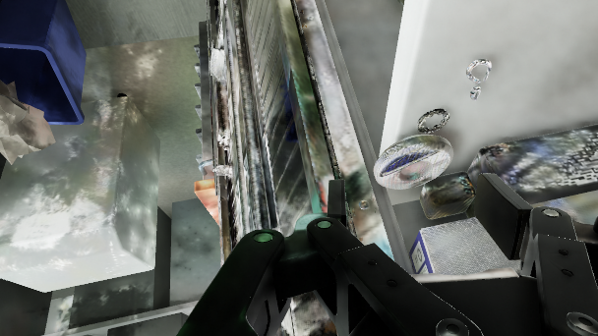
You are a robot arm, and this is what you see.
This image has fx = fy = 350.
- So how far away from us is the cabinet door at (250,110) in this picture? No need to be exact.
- 46 centimetres
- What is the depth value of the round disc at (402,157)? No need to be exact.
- 17 centimetres
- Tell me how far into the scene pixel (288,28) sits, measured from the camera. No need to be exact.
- 30 centimetres
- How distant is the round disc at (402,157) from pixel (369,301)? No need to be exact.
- 11 centimetres
